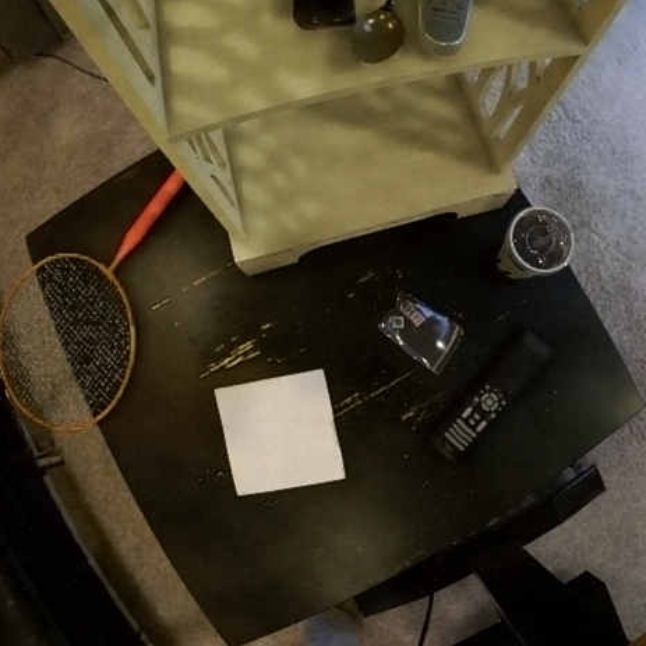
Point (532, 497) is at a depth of 1064 mm.
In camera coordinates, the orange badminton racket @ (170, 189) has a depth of 744 mm.
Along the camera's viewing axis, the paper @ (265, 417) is 729 mm out.
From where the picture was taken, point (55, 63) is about 1259 mm away.
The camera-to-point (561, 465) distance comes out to 696 mm.
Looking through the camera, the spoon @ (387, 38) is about 356 mm away.
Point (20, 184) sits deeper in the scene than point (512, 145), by 642 mm.
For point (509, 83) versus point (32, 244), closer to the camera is point (509, 83).
